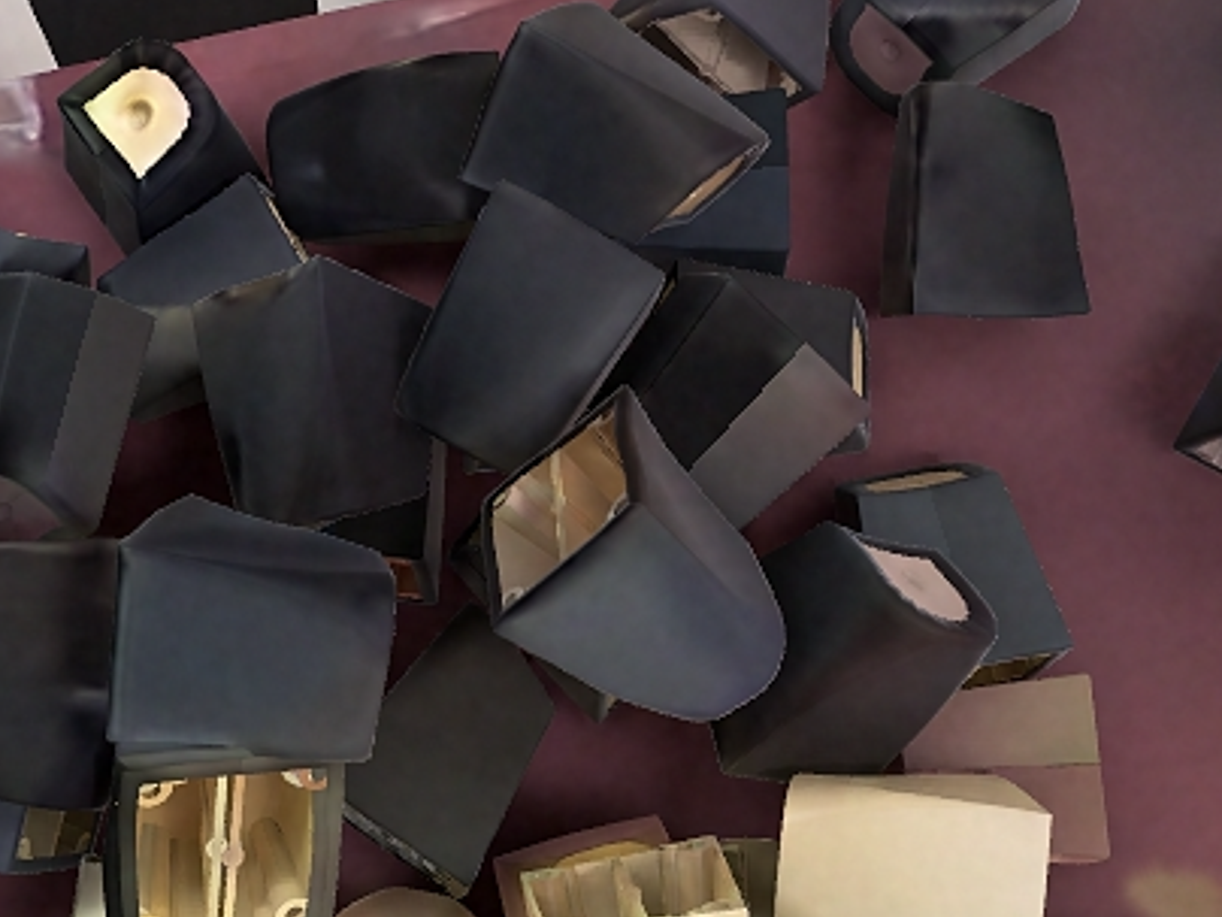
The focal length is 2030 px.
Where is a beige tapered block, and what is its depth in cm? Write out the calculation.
Position in the image: (872, 861)
Endpoints: (777, 868), (1046, 895)
Span in pixels = sqrt((1046 - 777)^2 + (895 - 868)^2) = 270 px
Real span ≈ 7.2 cm
Distance = focal length * real span / span in pixels = 2030 * 7.2 / 270 = 54.1 cm
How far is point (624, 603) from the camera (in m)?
0.539
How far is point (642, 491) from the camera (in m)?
0.526
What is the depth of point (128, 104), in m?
0.650
